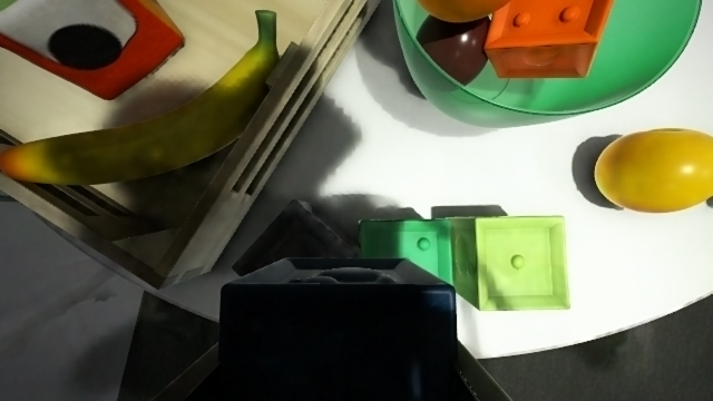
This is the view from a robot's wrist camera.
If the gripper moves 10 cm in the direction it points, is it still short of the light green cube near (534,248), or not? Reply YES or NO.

NO

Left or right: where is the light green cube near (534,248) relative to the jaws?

right

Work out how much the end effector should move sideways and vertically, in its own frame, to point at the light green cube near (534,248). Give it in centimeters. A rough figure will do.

right by 11 cm, up by 3 cm

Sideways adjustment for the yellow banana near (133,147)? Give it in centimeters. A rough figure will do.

left by 14 cm

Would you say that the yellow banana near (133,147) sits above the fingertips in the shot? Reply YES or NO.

YES

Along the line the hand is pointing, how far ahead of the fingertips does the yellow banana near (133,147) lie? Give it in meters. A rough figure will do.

0.08 m

